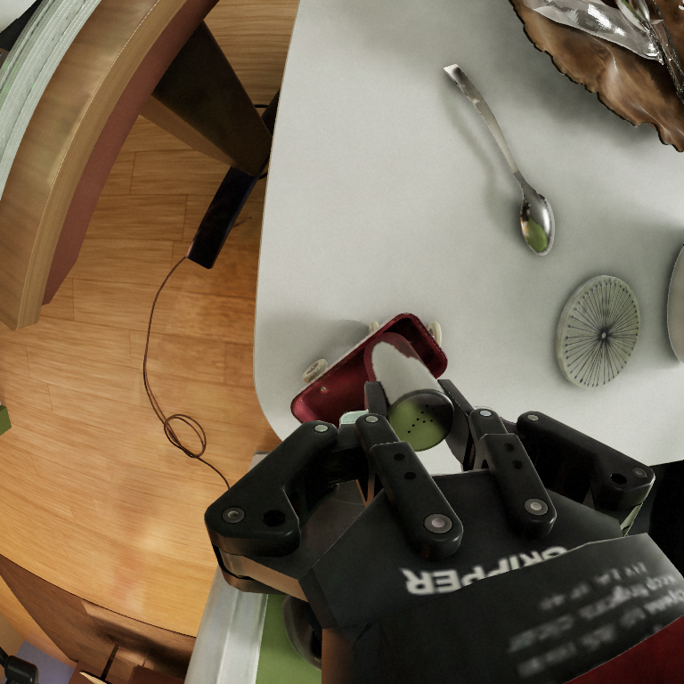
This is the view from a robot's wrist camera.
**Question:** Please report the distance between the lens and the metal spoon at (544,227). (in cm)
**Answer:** 21.7 centimeters

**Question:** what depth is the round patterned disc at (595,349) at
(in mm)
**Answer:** 251 millimeters

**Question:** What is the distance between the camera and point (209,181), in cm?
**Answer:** 87.8 centimeters

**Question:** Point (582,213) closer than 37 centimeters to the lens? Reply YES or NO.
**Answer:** YES

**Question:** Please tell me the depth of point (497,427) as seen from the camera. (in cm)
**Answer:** 11.3 centimeters

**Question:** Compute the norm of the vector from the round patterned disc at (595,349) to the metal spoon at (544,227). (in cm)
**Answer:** 12.1 centimeters

